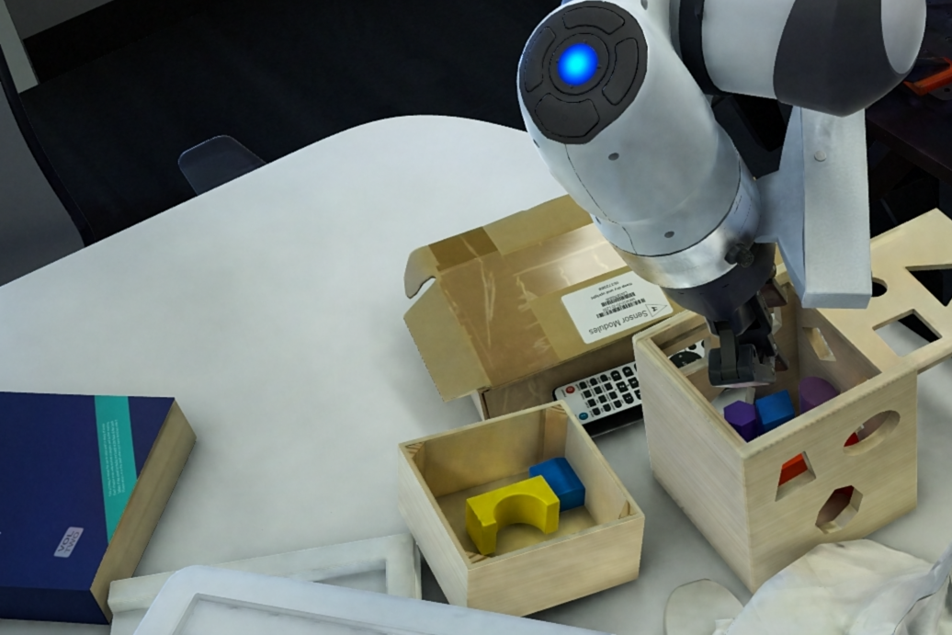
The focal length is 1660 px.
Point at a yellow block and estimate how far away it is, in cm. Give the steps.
Position in the image: (539, 501)
Endpoints: (466, 530), (558, 499)
Apparent span = √((558 − 466)² + (530 − 499)²) = 97 px
True span ≈ 7.0 cm
Depth = focal length × true span / apparent span = 1660 × 7.0 / 97 = 119.8 cm
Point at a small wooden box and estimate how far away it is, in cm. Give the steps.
Position in the image: (430, 493)
Endpoints: (416, 541), (623, 485)
Apparent span = √((623 − 416)² + (541 − 485)²) = 214 px
True span ≈ 15.2 cm
Depth = focal length × true span / apparent span = 1660 × 15.2 / 214 = 117.9 cm
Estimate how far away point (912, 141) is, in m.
1.261
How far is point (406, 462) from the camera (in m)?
1.161
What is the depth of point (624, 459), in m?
1.255
